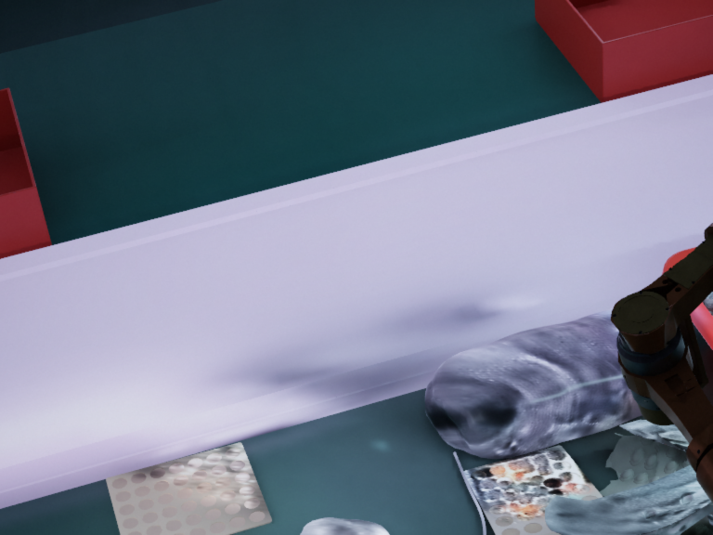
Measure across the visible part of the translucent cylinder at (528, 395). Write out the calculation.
True size ≈ 16.8 cm
Opposite edges: (511, 334), (544, 448)
Size in pixels = √((544 − 511)² + (448 − 334)²) = 119 px
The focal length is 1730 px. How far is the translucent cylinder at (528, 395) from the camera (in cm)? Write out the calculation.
Distance = focal length × true size / size in pixels = 1730 × 16.8 / 119 = 244.2 cm
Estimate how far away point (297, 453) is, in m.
2.398
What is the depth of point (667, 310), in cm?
166.1
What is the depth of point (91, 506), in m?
2.358
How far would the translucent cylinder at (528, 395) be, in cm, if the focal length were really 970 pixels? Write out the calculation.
Distance = focal length × true size / size in pixels = 970 × 16.8 / 119 = 136.9 cm
